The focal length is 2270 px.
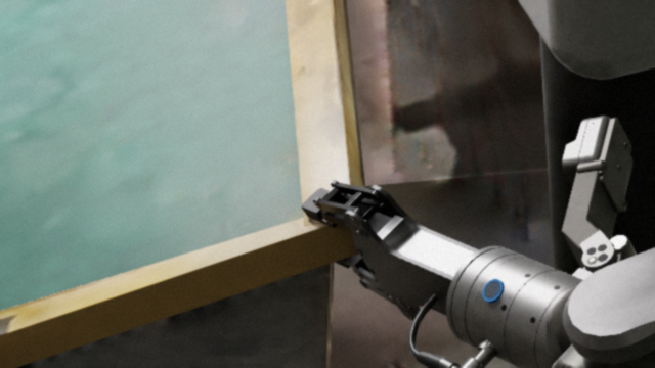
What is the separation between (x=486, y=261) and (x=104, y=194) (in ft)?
1.206

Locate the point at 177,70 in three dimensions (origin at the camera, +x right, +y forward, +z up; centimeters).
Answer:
(-10.6, 160.1, 8.0)

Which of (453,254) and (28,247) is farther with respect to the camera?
(28,247)

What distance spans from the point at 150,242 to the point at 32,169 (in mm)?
162

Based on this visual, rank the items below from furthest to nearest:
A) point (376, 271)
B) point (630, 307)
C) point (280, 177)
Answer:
1. point (280, 177)
2. point (376, 271)
3. point (630, 307)

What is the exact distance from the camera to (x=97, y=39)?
1.679 metres

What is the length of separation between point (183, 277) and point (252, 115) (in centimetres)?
18.4

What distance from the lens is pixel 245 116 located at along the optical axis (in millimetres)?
1522

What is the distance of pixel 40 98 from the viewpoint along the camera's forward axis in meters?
1.648

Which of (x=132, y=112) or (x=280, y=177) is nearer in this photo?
(x=280, y=177)

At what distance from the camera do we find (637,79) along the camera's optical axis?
1528 mm

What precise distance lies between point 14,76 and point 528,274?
23.44 inches

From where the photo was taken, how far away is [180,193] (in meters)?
1.484

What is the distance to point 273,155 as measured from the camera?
58.00 inches

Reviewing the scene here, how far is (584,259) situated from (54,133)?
0.507 meters

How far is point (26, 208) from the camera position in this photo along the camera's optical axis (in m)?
1.546

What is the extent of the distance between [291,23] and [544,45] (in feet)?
0.584

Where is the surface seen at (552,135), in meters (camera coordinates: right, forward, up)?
(0.159, 1.610, 0.034)

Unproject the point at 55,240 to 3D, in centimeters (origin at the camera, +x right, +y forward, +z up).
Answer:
(-18.0, 150.1, -3.8)

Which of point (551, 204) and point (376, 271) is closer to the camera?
point (376, 271)

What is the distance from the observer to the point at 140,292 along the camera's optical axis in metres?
1.379

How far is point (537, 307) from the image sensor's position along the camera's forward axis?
1195mm

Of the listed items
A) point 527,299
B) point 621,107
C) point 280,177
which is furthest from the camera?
point 621,107
